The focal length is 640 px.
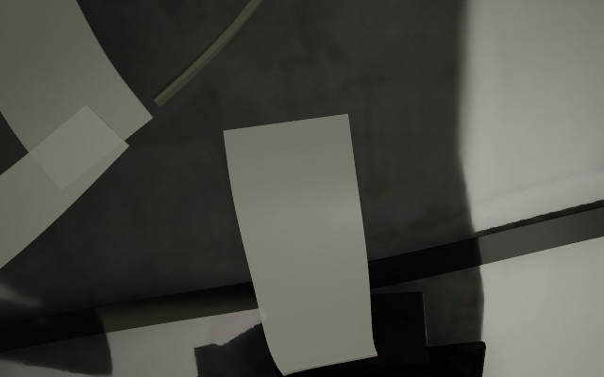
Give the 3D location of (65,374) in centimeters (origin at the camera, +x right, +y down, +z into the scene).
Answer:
(-4.2, 3.3, 11.5)

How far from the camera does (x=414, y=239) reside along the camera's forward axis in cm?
10.5

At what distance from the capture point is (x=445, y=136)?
0.321 feet

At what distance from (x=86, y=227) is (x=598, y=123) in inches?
3.22

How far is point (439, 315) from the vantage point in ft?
0.361

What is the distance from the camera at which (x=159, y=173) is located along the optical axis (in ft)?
0.330

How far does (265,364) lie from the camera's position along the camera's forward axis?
0.114 m

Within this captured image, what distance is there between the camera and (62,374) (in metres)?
0.115

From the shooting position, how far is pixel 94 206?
0.337 feet

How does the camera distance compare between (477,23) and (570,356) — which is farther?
(570,356)

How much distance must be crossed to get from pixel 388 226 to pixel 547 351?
3.8 cm

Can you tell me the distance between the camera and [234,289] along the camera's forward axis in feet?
0.351

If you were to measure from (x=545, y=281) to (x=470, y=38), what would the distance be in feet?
0.142

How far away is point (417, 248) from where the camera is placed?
0.345 feet

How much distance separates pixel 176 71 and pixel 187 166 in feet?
0.049

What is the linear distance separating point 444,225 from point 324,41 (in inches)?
1.39

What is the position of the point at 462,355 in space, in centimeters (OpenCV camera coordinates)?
(2.2, 2.3, 8.6)

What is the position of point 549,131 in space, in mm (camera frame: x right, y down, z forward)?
(38, -9, 97)

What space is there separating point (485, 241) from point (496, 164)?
13 millimetres
